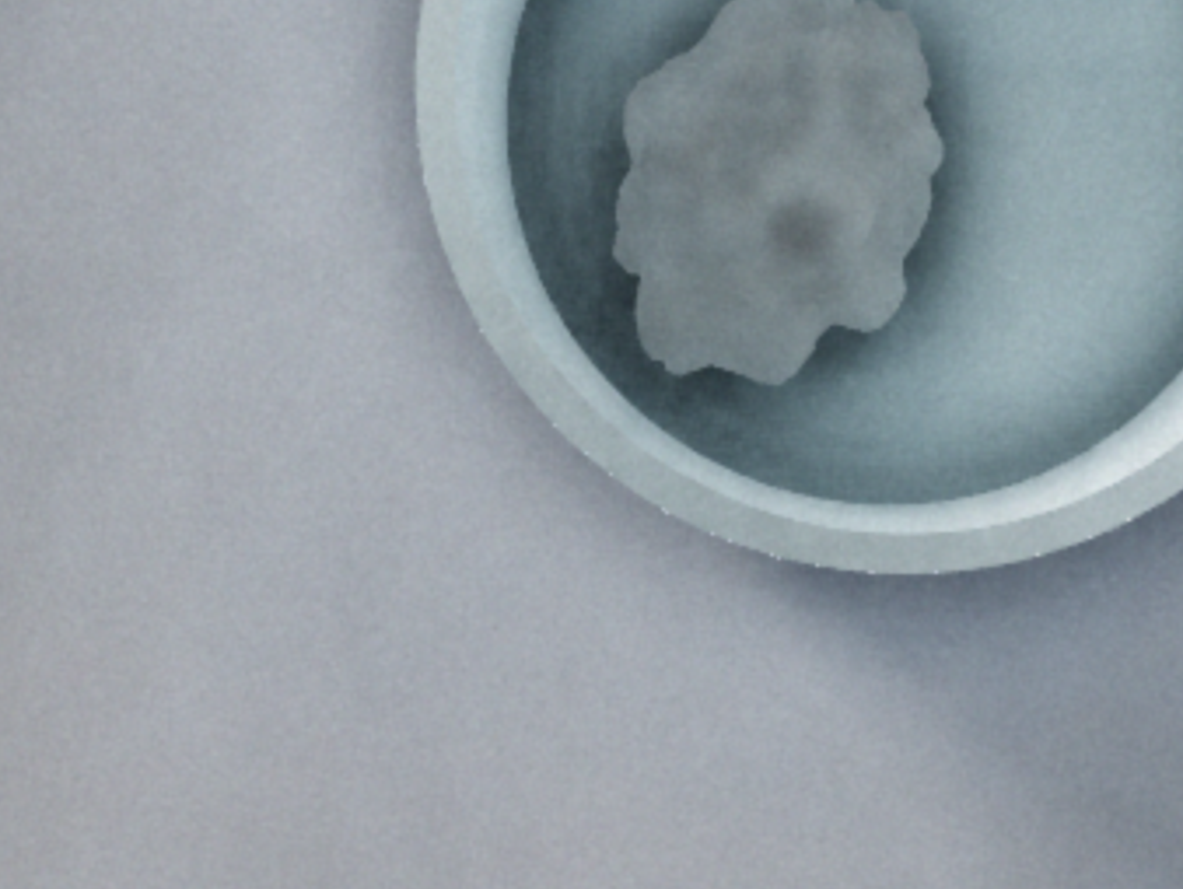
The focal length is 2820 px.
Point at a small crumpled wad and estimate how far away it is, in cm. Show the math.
Location: (803, 190)
Edges: (630, 166), (930, 190)
Apparent size = sqrt((930 - 630)^2 + (190 - 166)^2) = 301 px
True size ≈ 1.3 cm
Distance from the camera = focal length * true size / apparent size = 2820 * 1.3 / 301 = 12.2 cm
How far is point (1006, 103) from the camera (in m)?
0.126
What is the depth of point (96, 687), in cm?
12.8
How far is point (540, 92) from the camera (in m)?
0.126
